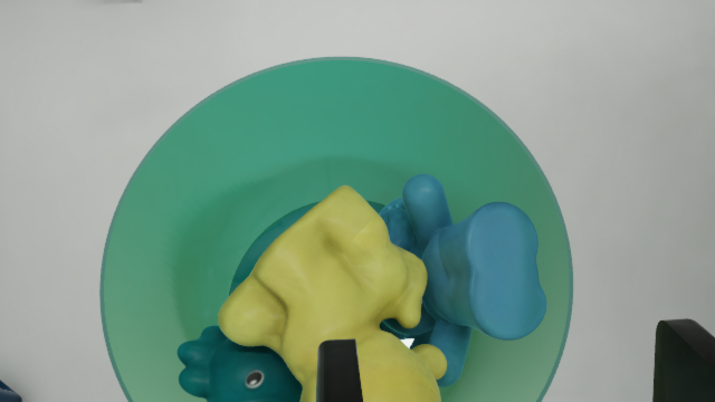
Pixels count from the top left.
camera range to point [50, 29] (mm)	402
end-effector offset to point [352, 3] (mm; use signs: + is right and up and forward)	(-17, 64, 259)
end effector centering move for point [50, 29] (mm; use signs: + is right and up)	(-158, 53)
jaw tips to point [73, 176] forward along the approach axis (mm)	223
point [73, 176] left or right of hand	left
